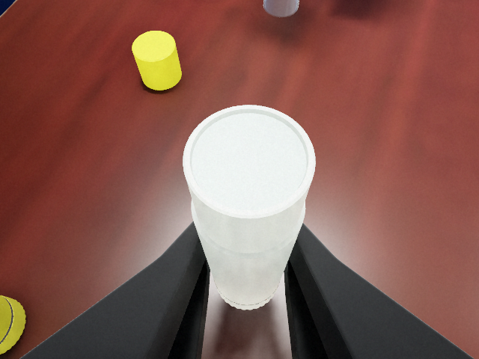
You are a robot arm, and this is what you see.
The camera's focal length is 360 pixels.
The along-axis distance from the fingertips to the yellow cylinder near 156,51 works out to 12.2 cm.
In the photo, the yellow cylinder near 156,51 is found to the left of the gripper.
